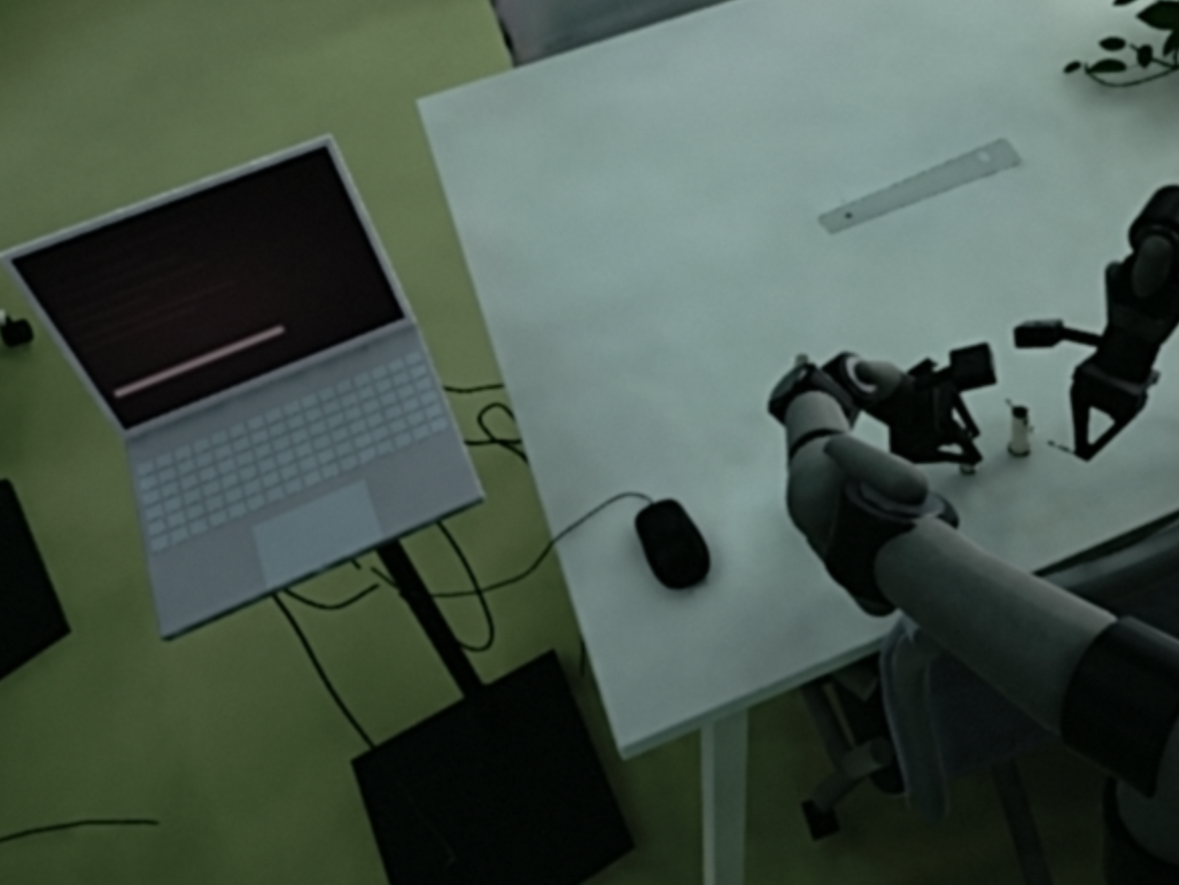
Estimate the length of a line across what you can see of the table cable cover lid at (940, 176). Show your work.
Physical size ≈ 29.5 cm
Edges: (820, 222), (1015, 149)
Size in the image = √((1015 - 820)² + (222 - 149)²) = 208 px
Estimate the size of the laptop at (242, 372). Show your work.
Physical size ≈ 38.5 cm
Edges: (167, 193), (327, 572)
Size in the image = √((327 - 167)² + (572 - 193)²) = 411 px
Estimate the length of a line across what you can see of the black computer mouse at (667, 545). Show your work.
Physical size ≈ 6.2 cm
Edges: (645, 557), (699, 530)
Size in the image = √((699 - 645)² + (557 - 530)²) = 60 px
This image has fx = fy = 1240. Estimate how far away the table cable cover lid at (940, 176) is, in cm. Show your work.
Depth = focal length × physical size / size in the image = 1240 × 29.5 / 208 = 175.9 cm
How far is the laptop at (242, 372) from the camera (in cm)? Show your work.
Depth = focal length × physical size / size in the image = 1240 × 38.5 / 411 = 116.2 cm
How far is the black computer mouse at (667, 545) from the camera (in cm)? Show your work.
Depth = focal length × physical size / size in the image = 1240 × 6.2 / 60 = 128.1 cm
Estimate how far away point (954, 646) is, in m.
0.798
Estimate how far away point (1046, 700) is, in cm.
73.5
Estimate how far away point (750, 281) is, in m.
1.600
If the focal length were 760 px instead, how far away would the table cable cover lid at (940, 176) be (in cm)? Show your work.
Depth = focal length × physical size / size in the image = 760 × 29.5 / 208 = 107.8 cm
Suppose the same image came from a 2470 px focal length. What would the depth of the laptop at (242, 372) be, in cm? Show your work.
Depth = focal length × physical size / size in the image = 2470 × 38.5 / 411 = 231.4 cm
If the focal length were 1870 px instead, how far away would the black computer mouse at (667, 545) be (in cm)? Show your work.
Depth = focal length × physical size / size in the image = 1870 × 6.2 / 60 = 193.2 cm
